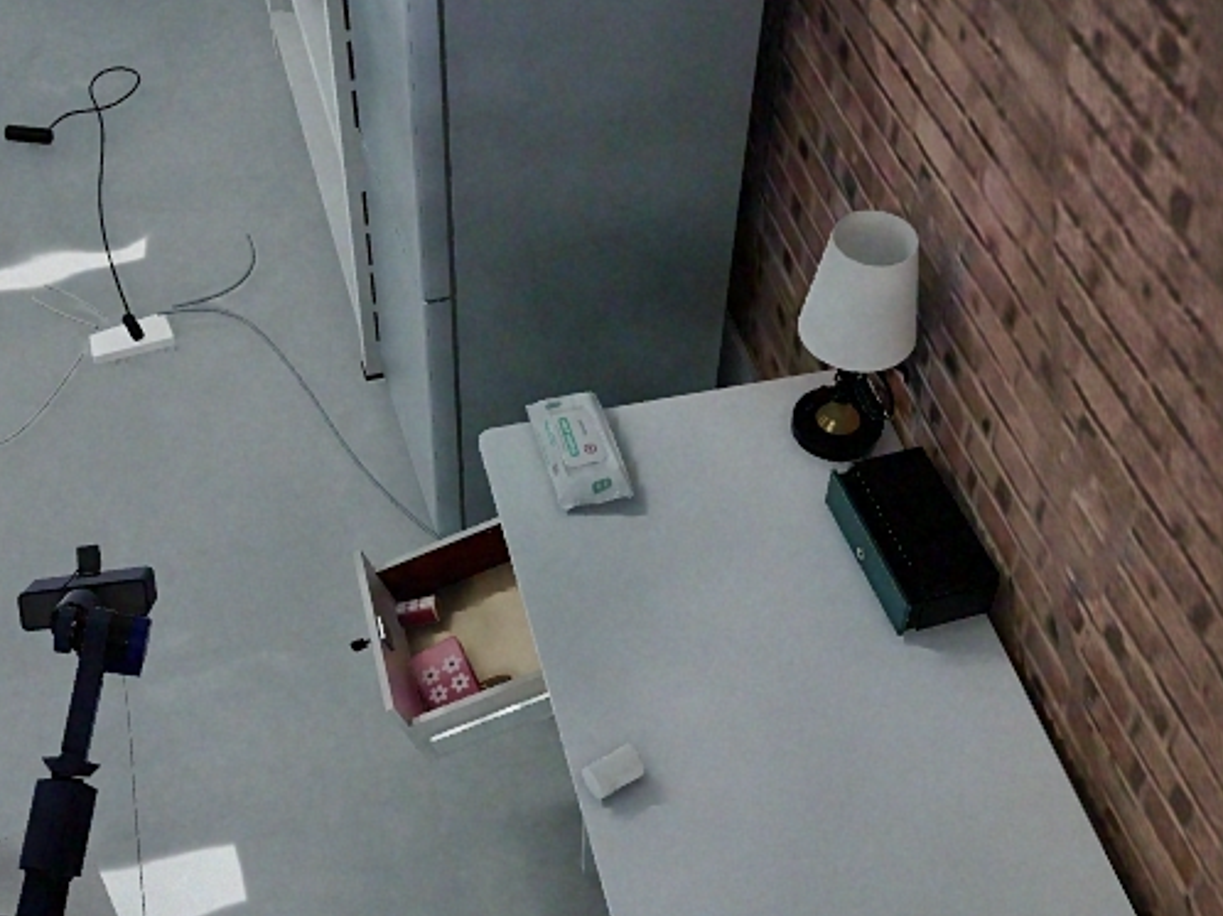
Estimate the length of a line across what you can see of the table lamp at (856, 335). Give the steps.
Real span: about 15.8 cm
Edges: (798, 332), (915, 340)
Span in the image = sqrt((915 - 798)^2 + (340 - 332)^2) = 117 px
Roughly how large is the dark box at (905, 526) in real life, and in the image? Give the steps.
Real span: about 25.4 cm
Edges: (869, 459), (957, 621)
Span in the image = sqrt((957 - 869)^2 + (621 - 459)^2) = 184 px
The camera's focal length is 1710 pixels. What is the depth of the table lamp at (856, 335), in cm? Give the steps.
Distance from the camera = focal length * real span / span in the image = 1710 * 15.8 / 117 = 230.9 cm
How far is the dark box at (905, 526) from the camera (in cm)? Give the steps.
Distance from the camera = focal length * real span / span in the image = 1710 * 25.4 / 184 = 236.1 cm
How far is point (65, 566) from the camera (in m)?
3.305
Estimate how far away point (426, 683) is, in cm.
260.9
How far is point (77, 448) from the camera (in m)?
3.504
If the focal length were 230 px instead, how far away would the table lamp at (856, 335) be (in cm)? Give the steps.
Distance from the camera = focal length * real span / span in the image = 230 * 15.8 / 117 = 31.1 cm
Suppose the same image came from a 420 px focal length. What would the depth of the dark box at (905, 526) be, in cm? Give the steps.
Distance from the camera = focal length * real span / span in the image = 420 * 25.4 / 184 = 58.0 cm
